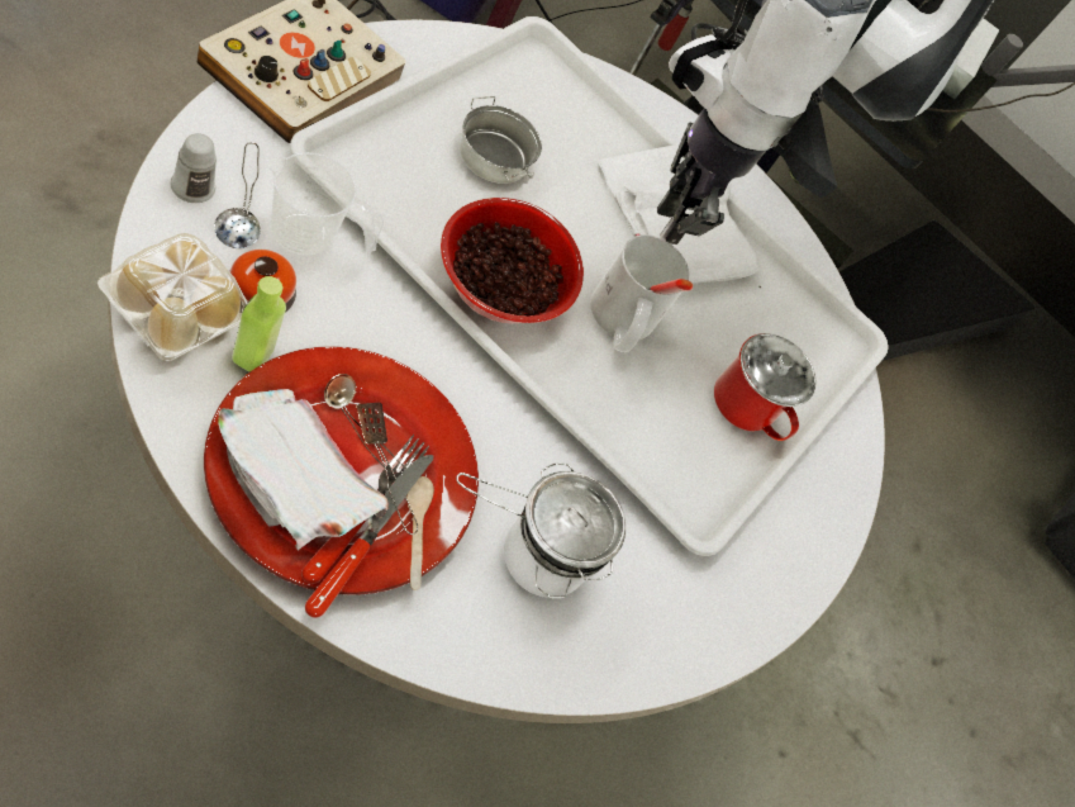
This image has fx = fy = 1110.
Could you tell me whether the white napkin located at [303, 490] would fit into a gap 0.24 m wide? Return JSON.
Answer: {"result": true}
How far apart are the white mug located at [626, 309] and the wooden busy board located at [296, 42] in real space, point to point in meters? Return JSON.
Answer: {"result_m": 0.50}
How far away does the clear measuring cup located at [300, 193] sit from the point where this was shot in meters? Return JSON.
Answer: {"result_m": 1.19}
